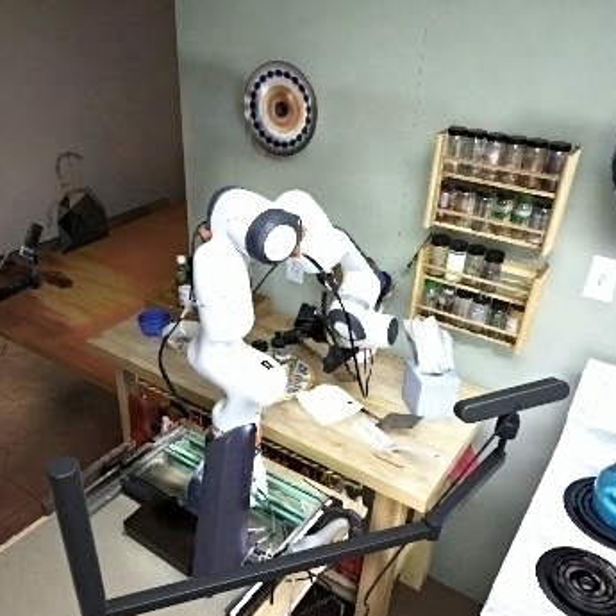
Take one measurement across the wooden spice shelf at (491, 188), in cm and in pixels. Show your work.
True span: about 32.8 cm
Edges: (430, 179), (567, 200)
Span in the image = sqrt((567 - 430)^2 + (200 - 179)^2) = 139 px
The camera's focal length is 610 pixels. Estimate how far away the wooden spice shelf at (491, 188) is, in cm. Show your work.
Distance = focal length * true span / span in the image = 610 * 32.8 / 139 = 143.9 cm
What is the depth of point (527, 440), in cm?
185.7
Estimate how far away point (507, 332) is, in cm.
164.2
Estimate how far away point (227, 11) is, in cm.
178.6
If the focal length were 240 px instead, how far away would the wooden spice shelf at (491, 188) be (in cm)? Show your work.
Distance = focal length * true span / span in the image = 240 * 32.8 / 139 = 56.6 cm
